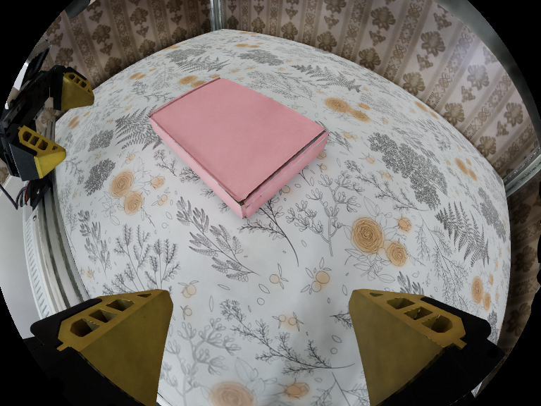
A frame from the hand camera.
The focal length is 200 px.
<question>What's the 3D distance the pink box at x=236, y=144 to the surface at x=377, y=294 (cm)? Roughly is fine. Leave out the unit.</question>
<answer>18</answer>
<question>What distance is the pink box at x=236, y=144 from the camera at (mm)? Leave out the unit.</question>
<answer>189</answer>
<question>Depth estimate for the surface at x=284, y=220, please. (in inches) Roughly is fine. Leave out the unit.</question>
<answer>7</answer>
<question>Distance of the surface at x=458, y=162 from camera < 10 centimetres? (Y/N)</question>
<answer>N</answer>
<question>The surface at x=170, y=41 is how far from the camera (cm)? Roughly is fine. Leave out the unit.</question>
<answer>50</answer>
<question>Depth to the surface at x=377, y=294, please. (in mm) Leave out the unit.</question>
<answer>76</answer>
